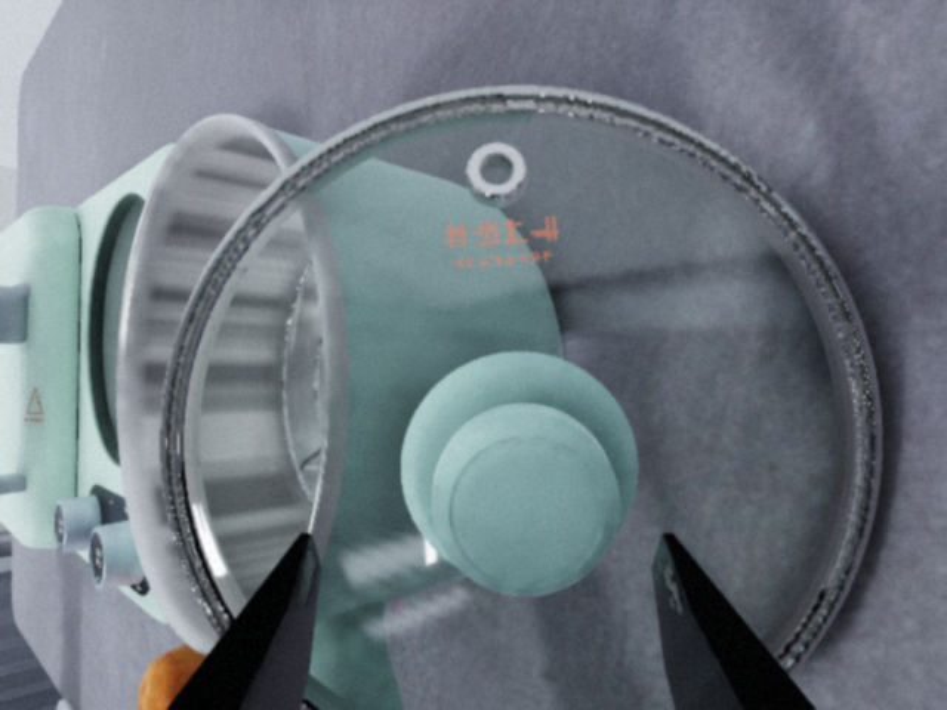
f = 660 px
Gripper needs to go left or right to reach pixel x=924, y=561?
Right.
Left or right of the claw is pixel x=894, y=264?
Right.
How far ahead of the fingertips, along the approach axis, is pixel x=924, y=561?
About 1.8cm.
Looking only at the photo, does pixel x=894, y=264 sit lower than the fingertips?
No.
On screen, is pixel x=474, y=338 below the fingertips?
No.
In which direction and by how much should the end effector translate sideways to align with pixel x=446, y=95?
0.8cm to the left.
